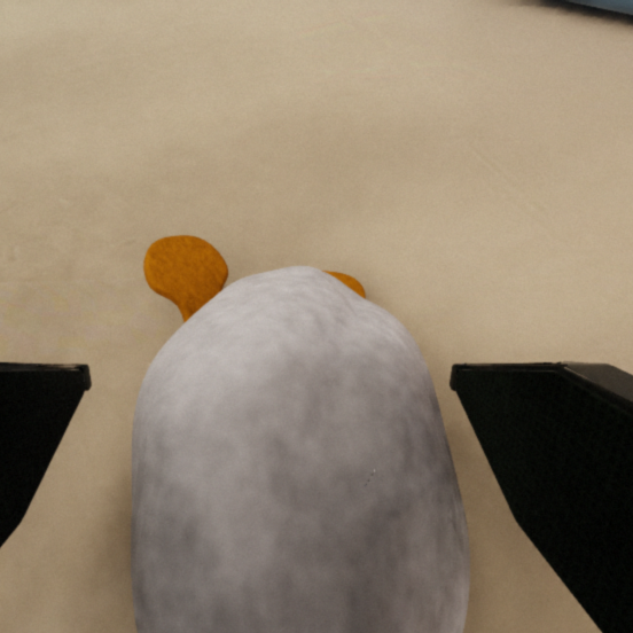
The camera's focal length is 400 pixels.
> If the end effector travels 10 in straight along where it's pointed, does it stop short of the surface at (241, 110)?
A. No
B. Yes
A
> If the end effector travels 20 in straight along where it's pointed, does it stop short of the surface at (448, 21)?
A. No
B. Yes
A
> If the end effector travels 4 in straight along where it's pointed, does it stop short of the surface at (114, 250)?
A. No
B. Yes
A
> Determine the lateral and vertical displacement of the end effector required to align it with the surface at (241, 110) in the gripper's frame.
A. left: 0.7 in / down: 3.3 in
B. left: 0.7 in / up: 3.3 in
B
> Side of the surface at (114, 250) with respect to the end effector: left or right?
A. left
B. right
A
